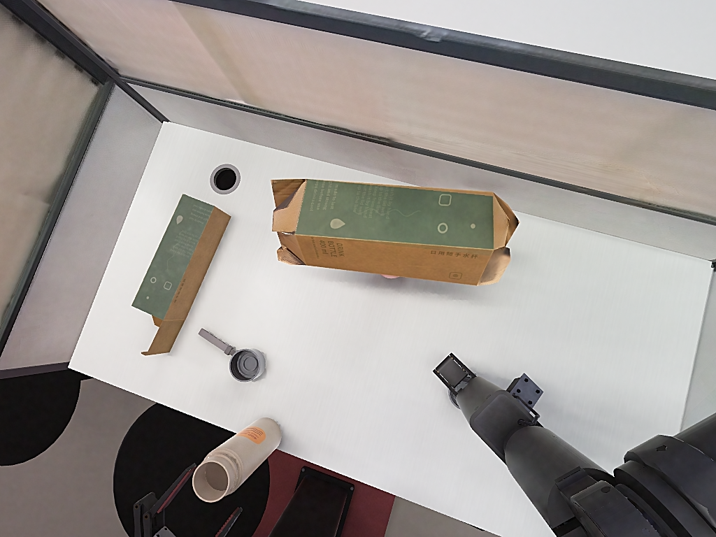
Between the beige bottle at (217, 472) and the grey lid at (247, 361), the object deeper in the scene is the grey lid.
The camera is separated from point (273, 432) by 58.6 cm.
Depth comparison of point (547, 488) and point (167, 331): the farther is point (167, 331).
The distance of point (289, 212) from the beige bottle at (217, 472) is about 36.8 cm.
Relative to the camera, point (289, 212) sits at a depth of 41.2 cm.
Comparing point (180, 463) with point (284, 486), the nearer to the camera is point (180, 463).
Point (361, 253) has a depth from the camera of 41.8 cm.
